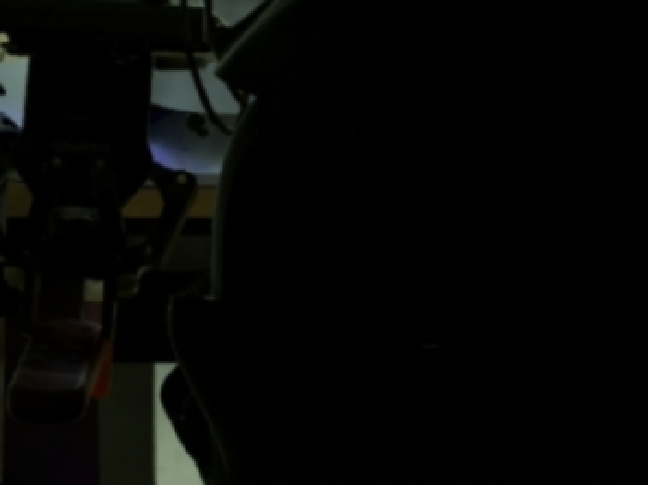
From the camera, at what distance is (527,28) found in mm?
981

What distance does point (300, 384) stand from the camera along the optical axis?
3.339 ft

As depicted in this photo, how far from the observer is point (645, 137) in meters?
0.974

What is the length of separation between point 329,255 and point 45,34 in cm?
38.0

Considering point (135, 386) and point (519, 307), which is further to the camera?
point (135, 386)

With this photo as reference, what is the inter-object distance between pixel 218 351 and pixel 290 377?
35 millimetres

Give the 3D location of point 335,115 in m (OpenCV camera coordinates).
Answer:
(0.005, -0.053, 0.989)

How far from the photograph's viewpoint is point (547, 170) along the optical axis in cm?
97.8

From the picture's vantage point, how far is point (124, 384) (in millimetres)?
2767

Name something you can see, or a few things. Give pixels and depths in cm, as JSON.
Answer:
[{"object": "remote", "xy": [67, 367], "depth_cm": 133.8}]

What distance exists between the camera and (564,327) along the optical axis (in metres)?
0.983

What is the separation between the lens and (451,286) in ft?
3.245

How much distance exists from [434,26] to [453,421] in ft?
0.541

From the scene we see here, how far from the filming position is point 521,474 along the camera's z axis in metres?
0.998

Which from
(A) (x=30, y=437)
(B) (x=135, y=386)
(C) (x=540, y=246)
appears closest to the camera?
(C) (x=540, y=246)

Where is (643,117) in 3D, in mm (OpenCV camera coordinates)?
(130, -51, 973)

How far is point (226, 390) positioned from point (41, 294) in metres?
0.697

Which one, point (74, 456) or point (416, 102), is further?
point (74, 456)
